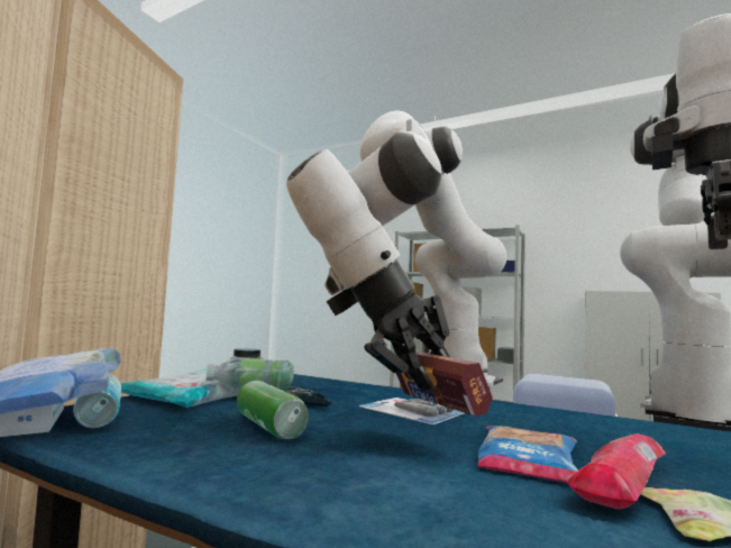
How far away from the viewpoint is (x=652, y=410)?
2.951 ft

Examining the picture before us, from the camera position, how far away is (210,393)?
76.2cm

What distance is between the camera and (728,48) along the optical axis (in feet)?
2.10

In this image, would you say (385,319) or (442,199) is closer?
(385,319)

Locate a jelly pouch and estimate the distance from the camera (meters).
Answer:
(713, 517), 0.392 meters

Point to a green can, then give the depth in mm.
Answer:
(259, 399), 611 mm

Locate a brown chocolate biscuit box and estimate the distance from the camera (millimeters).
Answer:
(448,380), 545 millimeters

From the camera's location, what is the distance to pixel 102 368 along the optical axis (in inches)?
21.71

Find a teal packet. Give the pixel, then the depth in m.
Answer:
[189,387], 0.734 m

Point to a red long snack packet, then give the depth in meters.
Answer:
[612, 471], 0.427 meters

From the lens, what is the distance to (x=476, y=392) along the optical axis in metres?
0.54

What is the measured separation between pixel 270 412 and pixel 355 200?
0.30 metres

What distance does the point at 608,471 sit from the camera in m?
0.43

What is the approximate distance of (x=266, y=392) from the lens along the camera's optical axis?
0.62 m

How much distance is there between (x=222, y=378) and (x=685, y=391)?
0.89m

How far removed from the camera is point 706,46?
0.65m

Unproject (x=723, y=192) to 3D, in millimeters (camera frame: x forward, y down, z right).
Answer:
(627, -112, 492)

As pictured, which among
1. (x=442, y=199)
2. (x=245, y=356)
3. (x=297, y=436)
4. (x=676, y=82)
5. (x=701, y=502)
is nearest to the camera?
(x=701, y=502)

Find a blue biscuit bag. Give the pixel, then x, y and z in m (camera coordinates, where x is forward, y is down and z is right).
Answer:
(501, 441), at (0.576, 0.219, 0.177)

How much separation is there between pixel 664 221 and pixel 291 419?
95.8cm

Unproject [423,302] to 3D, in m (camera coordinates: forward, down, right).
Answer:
(0.606, 0.039, 0.080)

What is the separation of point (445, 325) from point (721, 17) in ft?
1.94

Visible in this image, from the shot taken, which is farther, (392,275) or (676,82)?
(676,82)
